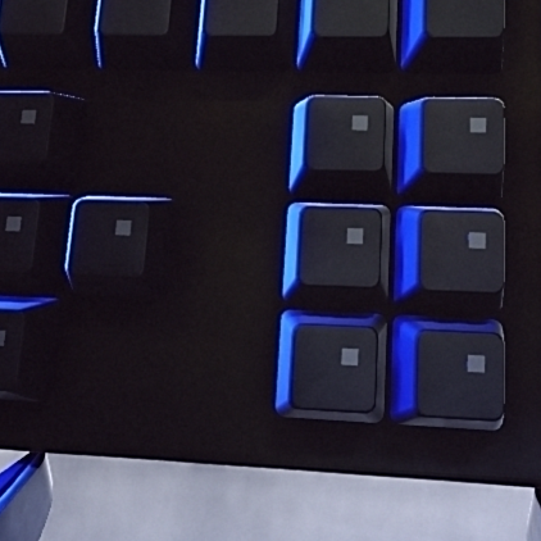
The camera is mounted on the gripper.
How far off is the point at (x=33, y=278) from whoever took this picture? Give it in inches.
Depth: 4.2 in.
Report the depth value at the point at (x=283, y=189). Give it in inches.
Close to 4.2 in.
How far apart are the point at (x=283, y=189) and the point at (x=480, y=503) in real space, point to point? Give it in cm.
roughly 8.8 cm
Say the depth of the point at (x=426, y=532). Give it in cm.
It's about 14.0 cm away.
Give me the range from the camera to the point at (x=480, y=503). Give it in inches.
It's roughly 5.5 in from the lens.
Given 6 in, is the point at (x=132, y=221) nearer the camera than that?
yep
